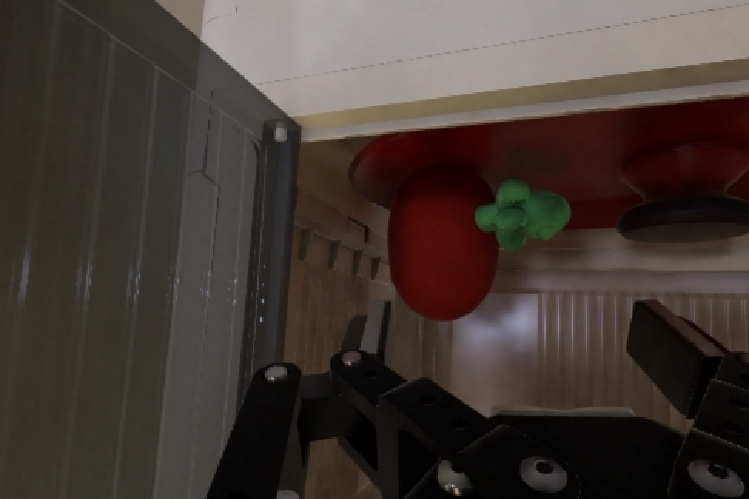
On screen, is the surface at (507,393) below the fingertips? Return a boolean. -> true
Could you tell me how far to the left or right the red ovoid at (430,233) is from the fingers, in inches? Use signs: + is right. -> -1.0
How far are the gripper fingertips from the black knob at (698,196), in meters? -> 0.137
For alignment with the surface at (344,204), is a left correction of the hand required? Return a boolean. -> true
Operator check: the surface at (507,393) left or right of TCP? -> right
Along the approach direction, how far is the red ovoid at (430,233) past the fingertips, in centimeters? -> 8.9
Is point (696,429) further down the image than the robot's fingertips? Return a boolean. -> true
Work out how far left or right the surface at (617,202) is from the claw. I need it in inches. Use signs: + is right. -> +4.8
